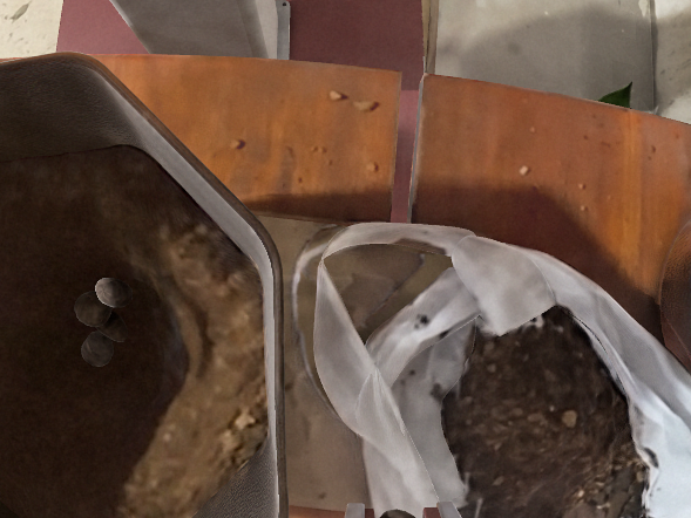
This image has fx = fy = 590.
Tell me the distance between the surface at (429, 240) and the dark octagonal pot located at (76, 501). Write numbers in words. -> one hundred eighty-seven millimetres
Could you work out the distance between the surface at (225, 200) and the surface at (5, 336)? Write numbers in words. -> one hundred forty millimetres
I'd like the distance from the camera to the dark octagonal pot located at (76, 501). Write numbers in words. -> two hundred six millimetres
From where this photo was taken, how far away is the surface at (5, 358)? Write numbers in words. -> two hundred nine millimetres
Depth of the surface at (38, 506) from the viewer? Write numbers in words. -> two hundred four millimetres
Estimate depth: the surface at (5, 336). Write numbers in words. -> two hundred nine millimetres
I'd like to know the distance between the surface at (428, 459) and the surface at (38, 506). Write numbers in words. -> one hundred seventy-five millimetres
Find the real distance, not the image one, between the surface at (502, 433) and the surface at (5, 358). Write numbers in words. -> two hundred nineteen millimetres
